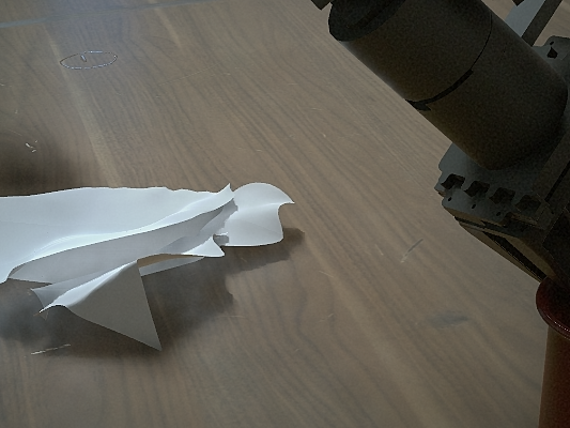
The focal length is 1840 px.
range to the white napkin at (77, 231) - 1177 millimeters.
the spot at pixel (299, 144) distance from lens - 1351 millimeters.
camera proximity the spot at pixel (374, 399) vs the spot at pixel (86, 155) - The spot at pixel (374, 399).
